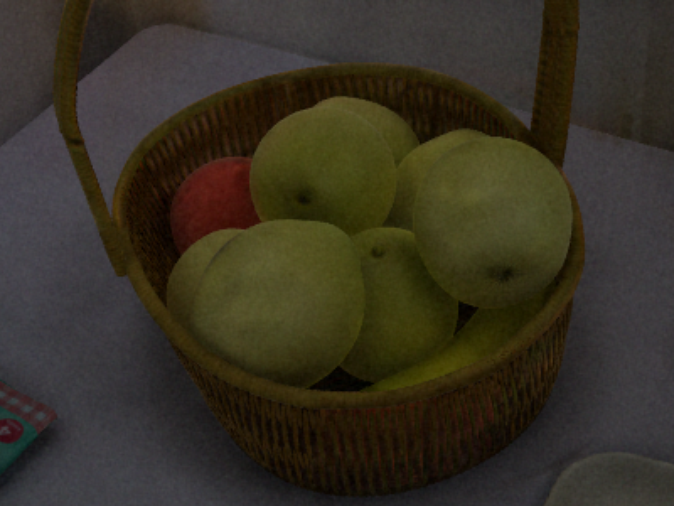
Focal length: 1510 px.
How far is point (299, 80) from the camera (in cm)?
85.3
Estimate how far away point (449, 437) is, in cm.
68.2
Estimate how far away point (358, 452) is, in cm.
68.1
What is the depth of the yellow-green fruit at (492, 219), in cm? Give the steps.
True size ≈ 7.8 cm
Edge pixels: (492, 137), (492, 308)
Size in pixels = 308 - 137 = 171 px
Depth = focal length · true size / size in pixels = 1510 · 7.8 / 171 = 68.9 cm
